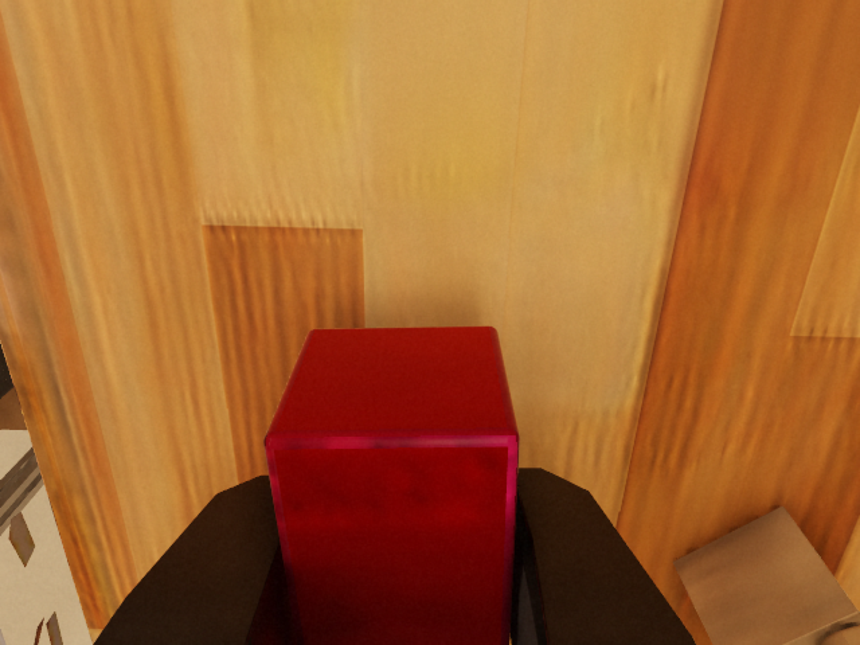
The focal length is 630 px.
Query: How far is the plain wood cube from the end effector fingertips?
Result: Distance is 9.2 cm.
